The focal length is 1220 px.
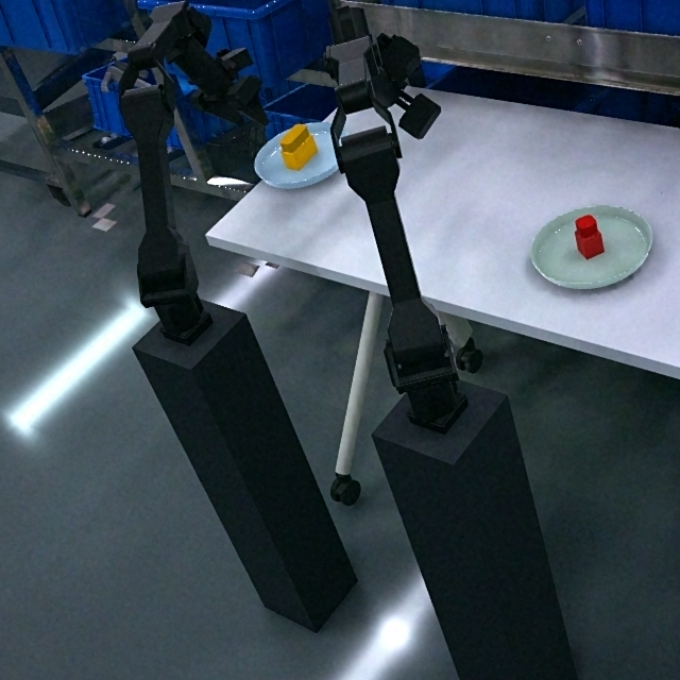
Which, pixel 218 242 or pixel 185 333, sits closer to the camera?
pixel 185 333

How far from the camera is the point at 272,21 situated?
250.0cm

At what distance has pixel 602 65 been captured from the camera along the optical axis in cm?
201.8

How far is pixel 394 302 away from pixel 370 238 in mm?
436

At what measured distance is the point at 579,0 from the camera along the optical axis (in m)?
2.17

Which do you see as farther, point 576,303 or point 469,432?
point 576,303

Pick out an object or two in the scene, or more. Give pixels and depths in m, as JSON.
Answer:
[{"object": "green plate", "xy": [563, 251], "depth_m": 1.866}, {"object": "red block", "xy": [593, 241], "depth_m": 1.818}, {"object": "yellow block", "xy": [304, 141], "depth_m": 2.224}]

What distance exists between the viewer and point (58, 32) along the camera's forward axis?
2.94 meters

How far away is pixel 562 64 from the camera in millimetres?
2076

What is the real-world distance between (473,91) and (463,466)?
1166 millimetres

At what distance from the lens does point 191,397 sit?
200.2cm

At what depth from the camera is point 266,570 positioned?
233.3 centimetres

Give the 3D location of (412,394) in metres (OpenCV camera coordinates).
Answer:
(0.098, 0.074, 1.648)

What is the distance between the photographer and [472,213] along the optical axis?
2.01 meters

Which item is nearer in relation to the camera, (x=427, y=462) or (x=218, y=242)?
(x=427, y=462)

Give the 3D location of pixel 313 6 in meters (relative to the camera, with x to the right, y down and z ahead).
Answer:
(-0.056, -0.711, 2.607)

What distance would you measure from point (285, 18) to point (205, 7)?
0.17m

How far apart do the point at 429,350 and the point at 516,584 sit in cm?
46.9
